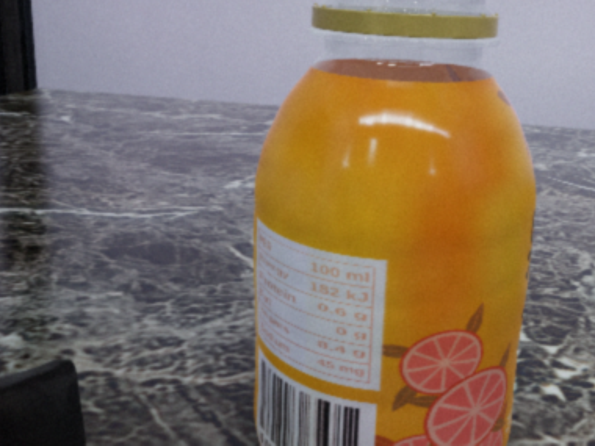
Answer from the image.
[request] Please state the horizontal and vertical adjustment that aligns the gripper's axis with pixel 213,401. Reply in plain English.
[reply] Aligning the claw with pixel 213,401 in the end effector's frame takes 5.0 cm to the left and 4.9 cm down.
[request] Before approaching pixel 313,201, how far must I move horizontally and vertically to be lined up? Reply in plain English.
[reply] Aligning the claw with pixel 313,201 in the end effector's frame takes 1.7 cm to the left and 1.8 cm up.
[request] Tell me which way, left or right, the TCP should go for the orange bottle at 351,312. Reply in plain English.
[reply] For alignment with the orange bottle at 351,312, the direction of travel is left.
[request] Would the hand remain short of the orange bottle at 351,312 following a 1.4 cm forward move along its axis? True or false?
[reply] True
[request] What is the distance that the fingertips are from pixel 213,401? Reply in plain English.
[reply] From the fingertips, the distance to pixel 213,401 comes to 10.2 cm.
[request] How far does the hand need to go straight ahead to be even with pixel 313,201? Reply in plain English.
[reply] The gripper's remaining advance to be level with pixel 313,201 is 3.6 cm.
